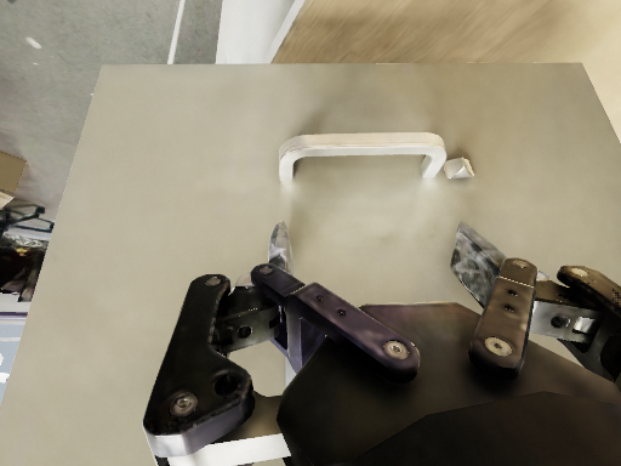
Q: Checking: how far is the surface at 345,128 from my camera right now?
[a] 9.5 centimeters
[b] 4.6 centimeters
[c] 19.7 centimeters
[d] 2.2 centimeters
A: c
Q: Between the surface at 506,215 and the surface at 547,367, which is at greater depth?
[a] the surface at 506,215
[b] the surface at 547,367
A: a
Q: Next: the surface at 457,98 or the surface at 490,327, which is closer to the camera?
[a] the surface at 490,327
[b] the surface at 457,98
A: a
